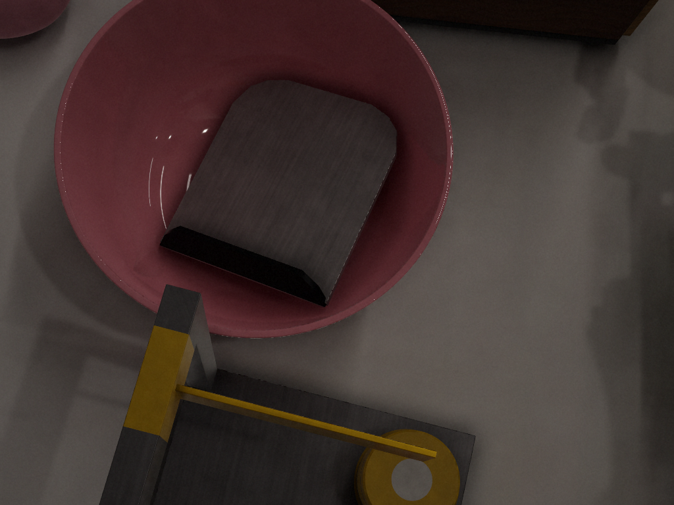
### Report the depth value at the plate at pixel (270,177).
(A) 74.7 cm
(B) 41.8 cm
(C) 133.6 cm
(B)

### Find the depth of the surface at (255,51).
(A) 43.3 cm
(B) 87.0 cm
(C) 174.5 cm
(A)

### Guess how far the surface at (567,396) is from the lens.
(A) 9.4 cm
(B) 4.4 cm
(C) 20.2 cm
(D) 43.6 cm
(D)

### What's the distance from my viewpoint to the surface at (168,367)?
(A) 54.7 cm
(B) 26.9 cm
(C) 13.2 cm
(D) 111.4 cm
(B)

